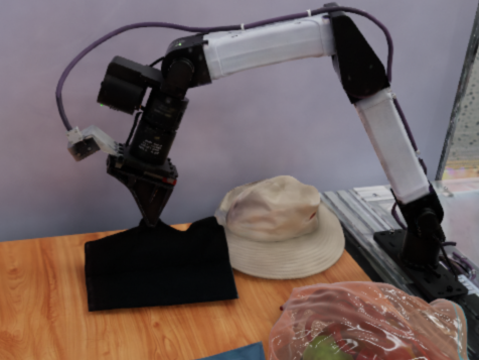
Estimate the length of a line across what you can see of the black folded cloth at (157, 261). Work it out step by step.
True size ≈ 22.2 cm
Endpoints: (84, 267), (229, 256)
Size in pixels = √((229 - 84)² + (267 - 256)²) = 145 px
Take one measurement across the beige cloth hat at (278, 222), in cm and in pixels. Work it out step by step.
True size ≈ 18.5 cm
Endpoints: (264, 179), (297, 279)
Size in pixels = √((297 - 264)² + (279 - 179)²) = 105 px
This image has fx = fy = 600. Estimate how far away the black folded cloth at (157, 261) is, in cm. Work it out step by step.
Distance = focal length · true size / size in pixels = 600 · 22.2 / 145 = 91.9 cm
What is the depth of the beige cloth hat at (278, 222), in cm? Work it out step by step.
Distance = focal length · true size / size in pixels = 600 · 18.5 / 105 = 105.7 cm
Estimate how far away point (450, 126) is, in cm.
137.7
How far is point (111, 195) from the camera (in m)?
1.113
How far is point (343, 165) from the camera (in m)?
1.291
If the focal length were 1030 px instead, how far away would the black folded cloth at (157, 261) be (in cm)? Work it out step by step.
Distance = focal length · true size / size in pixels = 1030 · 22.2 / 145 = 157.7 cm
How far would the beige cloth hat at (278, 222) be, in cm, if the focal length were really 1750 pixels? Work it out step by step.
Distance = focal length · true size / size in pixels = 1750 · 18.5 / 105 = 308.3 cm
